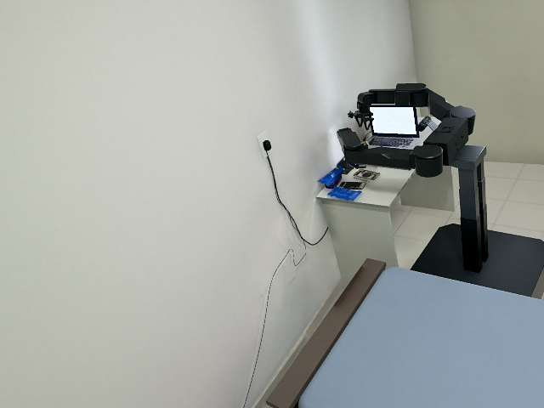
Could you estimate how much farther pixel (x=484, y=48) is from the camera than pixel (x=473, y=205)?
Roughly 1.05 m.

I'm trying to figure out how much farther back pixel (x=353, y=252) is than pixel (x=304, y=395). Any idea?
Roughly 0.87 m.

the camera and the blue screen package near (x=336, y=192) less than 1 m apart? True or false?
False.

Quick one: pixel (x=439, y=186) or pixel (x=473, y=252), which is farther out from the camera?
Pixel (x=439, y=186).

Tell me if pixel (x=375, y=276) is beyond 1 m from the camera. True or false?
True.

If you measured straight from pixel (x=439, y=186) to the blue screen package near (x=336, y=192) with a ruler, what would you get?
Roughly 1.12 m.

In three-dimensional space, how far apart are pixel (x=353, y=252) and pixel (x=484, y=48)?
Roughly 1.84 m.

